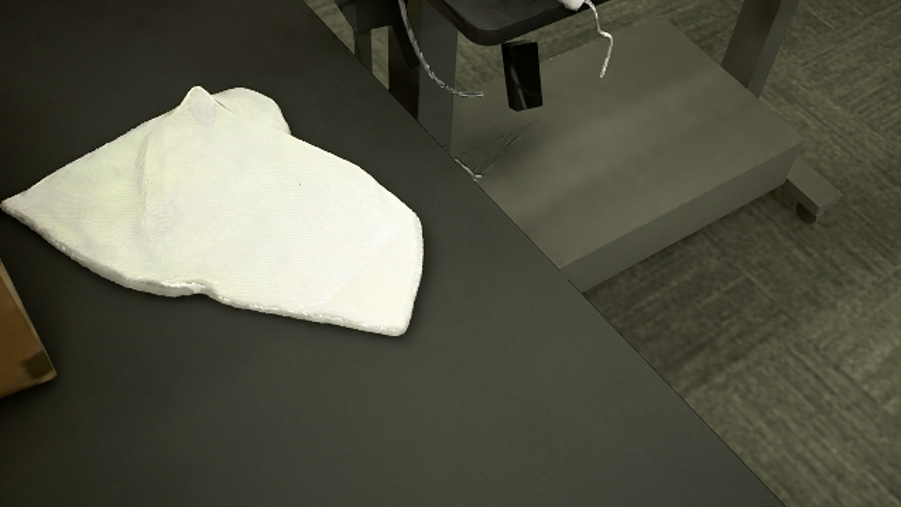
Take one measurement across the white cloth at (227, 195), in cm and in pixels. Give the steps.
Physical size ≈ 32.4 cm
Edge pixels: (62, 166), (421, 230)
Size in pixels = √((421 - 62)² + (230 - 166)²) = 365 px
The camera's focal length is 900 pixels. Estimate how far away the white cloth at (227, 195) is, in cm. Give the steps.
Depth = focal length · physical size / size in pixels = 900 · 32.4 / 365 = 79.9 cm
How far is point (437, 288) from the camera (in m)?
0.776
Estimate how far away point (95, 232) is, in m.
0.751
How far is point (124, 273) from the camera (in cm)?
72.8
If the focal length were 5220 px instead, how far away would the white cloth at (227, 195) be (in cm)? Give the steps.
Depth = focal length · physical size / size in pixels = 5220 · 32.4 / 365 = 463.4 cm
